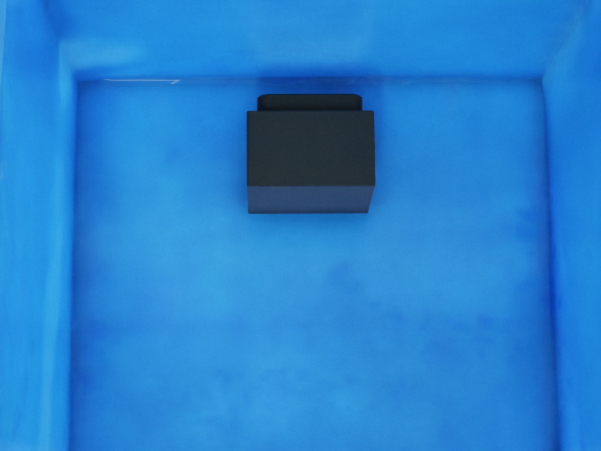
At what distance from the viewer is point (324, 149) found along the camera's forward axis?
0.43 m

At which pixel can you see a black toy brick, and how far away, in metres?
(287, 169), 0.427 metres

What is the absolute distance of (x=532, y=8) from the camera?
0.41 meters

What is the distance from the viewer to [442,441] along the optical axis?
0.45 m

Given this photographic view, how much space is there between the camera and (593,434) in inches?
15.88

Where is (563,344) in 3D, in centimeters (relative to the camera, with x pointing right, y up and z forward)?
(6.7, -3.0, 43.9)

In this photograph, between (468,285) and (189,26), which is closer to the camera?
(189,26)

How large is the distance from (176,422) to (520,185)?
110 millimetres

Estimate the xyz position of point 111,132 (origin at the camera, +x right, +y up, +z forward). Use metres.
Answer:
(-0.050, 0.025, 0.461)

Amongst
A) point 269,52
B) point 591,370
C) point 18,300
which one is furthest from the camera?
point 269,52

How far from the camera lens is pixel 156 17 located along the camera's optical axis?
0.42 meters

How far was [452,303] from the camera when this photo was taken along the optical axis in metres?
0.45

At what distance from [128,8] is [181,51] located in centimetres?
3.4

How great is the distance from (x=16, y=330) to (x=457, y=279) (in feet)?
0.45

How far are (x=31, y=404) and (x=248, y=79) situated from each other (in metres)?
0.12

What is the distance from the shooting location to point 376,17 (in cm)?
41.9

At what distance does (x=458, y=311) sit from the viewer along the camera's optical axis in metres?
0.45

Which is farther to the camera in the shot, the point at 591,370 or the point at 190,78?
the point at 190,78
